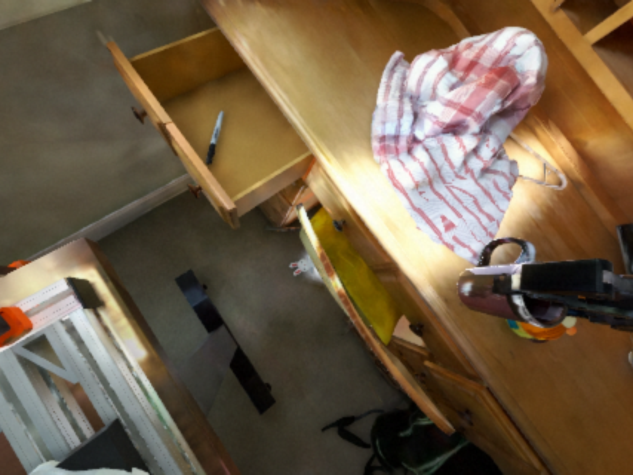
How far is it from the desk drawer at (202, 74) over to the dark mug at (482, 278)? 659 millimeters
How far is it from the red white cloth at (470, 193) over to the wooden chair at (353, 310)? 319 millimeters
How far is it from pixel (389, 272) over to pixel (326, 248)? 199 millimeters
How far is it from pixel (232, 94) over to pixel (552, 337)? 781 millimeters
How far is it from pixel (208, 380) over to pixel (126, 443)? 308 millimeters
